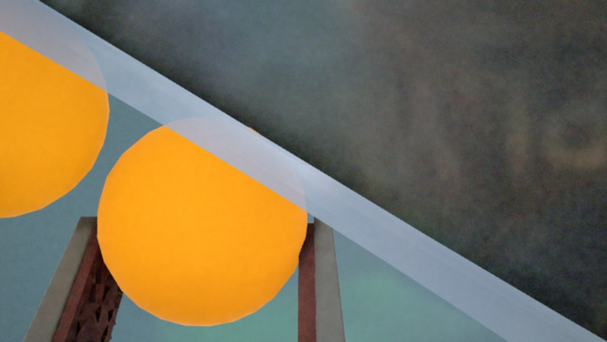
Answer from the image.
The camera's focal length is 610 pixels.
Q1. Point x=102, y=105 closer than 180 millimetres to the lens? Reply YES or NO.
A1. YES

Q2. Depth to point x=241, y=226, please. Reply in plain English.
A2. Maybe 102 millimetres.

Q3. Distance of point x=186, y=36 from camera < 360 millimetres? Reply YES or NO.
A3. YES

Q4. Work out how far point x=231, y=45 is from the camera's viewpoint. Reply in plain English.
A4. The camera is 154 millimetres from point x=231, y=45.

